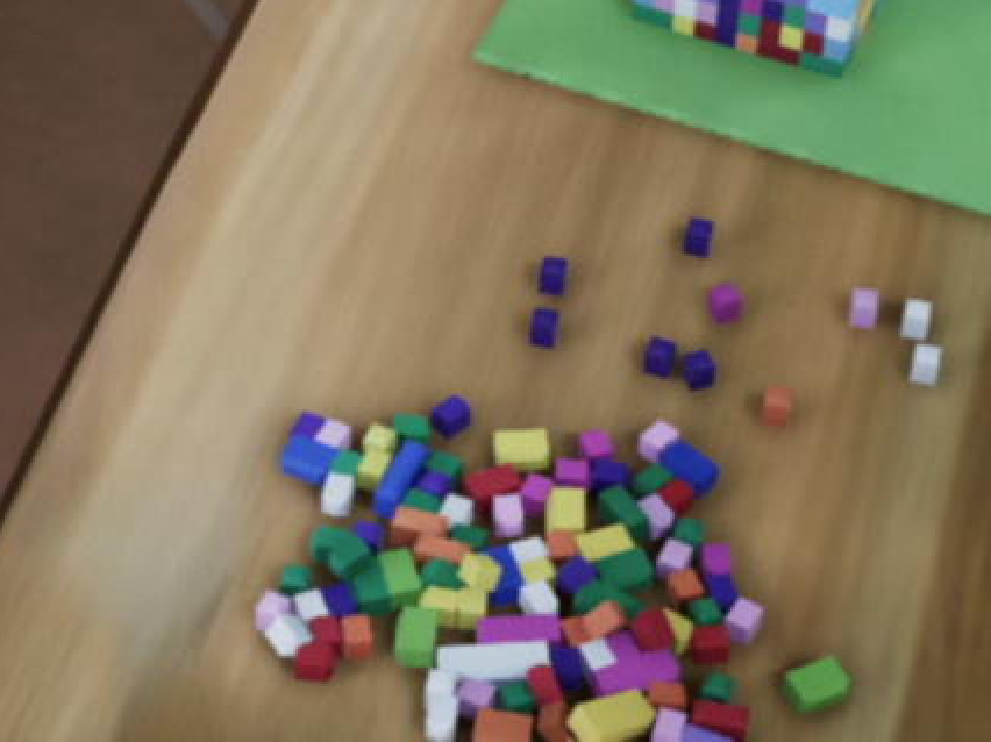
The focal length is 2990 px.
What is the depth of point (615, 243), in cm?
101.4
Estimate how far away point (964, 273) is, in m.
1.006
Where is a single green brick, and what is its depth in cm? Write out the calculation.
Pixel: (822, 675)
Edges: (786, 697), (844, 674)
Size in pixels = sqrt((844 - 786)**2 + (697 - 674)**2) = 62 px
True size ~ 1.8 cm
Depth = focal length * true size / size in pixels = 2990 * 1.8 / 62 = 86.8 cm
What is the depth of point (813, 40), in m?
1.060
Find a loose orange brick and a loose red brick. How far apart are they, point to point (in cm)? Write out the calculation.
Loose orange brick: at (454, 550), depth ~ 90.5 cm
Loose red brick: at (708, 712), depth ~ 86.4 cm
Gap in the image plane ~ 8.4 cm
Depth gap = 90.5 - 86.4 = 4.1 cm
Total distance = sqrt(gap in the image plane**2 + depth gap**2) = sqrt(8.4**2 + 4.1**2) = 9.3 cm
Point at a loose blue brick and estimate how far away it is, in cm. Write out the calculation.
Pixel: (315, 468)
Edges: (282, 451), (329, 466)
Size in pixels = sqrt((329 - 282)**2 + (466 - 451)**2) = 49 px
True size ~ 1.6 cm
Depth = focal length * true size / size in pixels = 2990 * 1.6 / 49 = 97.6 cm
